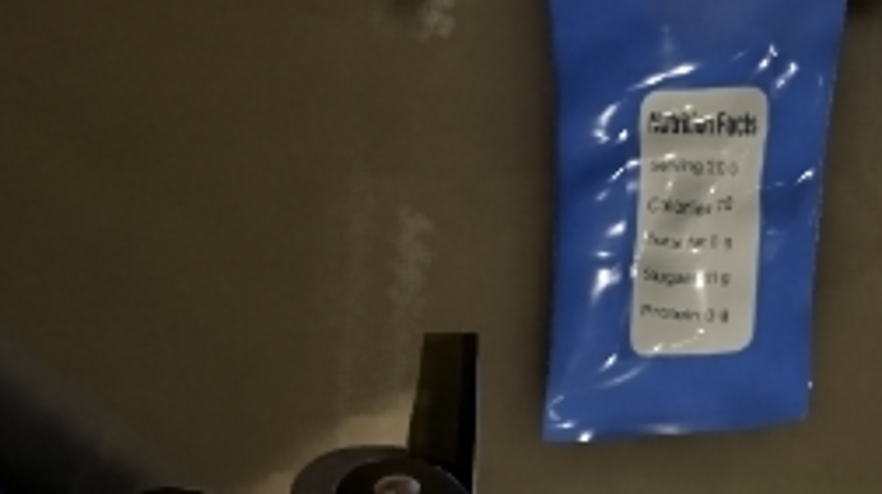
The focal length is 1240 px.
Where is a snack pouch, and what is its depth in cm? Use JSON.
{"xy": [680, 12], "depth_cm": 19.7}
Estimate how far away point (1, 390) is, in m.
0.22
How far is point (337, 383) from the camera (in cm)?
22.6
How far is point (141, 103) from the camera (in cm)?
20.8
